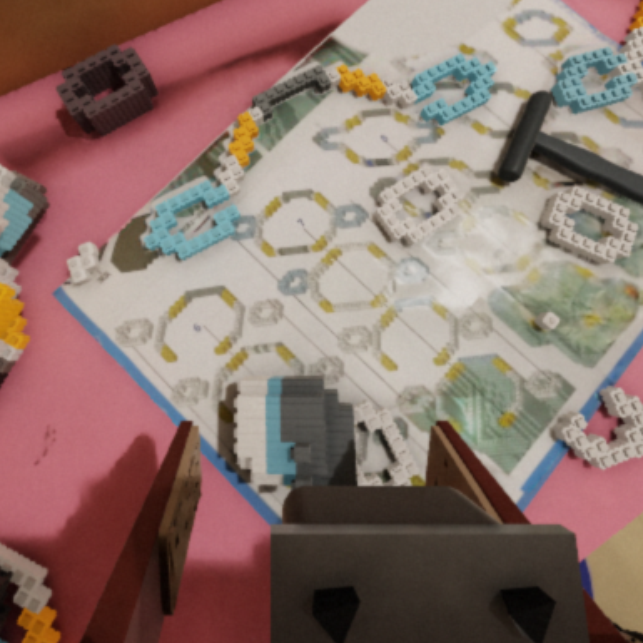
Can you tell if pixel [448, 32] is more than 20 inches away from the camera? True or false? False
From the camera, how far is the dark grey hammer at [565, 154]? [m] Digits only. 0.205
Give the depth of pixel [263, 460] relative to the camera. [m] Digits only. 0.162
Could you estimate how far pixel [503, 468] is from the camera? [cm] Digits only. 20.2
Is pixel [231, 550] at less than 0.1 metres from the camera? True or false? False
